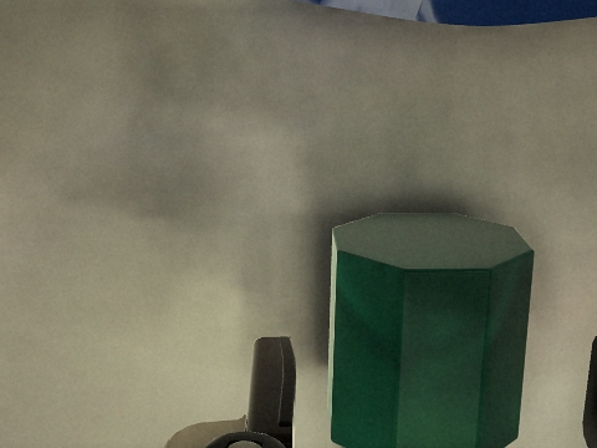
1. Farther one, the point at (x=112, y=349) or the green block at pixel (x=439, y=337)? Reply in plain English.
The point at (x=112, y=349) is deeper.
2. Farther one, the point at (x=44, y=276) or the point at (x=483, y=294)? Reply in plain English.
The point at (x=44, y=276) is deeper.
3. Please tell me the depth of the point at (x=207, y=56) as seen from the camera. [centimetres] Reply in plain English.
It's 18.3 centimetres away.
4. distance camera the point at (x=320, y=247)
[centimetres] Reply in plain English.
It's roughly 19.5 centimetres from the lens.
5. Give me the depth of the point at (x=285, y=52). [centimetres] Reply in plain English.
The depth is 18.3 centimetres.
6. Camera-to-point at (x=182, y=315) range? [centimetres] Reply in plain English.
Roughly 19.8 centimetres.
